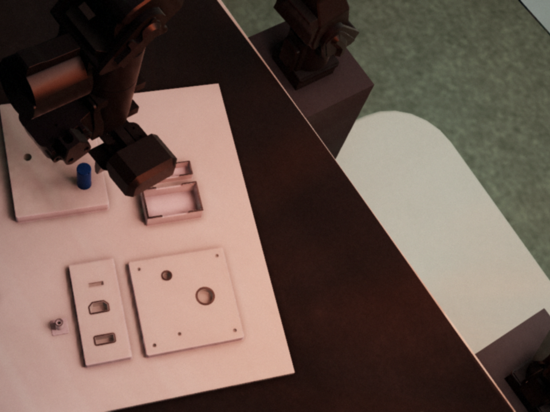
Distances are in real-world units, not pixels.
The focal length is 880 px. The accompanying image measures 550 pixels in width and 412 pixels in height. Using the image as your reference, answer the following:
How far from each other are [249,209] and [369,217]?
0.151 m

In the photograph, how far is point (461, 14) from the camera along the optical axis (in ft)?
7.849

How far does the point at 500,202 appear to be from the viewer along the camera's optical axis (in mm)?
2157

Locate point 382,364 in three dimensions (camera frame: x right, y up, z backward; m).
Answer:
(0.123, -0.181, -1.009)

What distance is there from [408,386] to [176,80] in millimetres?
473

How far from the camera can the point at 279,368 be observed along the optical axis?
97.7 cm

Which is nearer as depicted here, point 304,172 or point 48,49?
point 48,49

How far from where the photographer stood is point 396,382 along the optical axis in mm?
1003

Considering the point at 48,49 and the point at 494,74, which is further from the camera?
the point at 494,74

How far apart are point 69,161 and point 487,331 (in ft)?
3.508

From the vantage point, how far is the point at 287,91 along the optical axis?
45.20 inches

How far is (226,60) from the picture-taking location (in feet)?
3.768

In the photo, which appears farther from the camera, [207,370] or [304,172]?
[304,172]

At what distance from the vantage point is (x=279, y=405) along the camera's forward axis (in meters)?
0.966

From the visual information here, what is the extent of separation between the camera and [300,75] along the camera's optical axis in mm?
1131

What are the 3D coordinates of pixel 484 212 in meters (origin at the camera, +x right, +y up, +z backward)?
(0.423, -0.012, -1.785)

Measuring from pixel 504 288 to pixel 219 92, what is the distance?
0.848 m
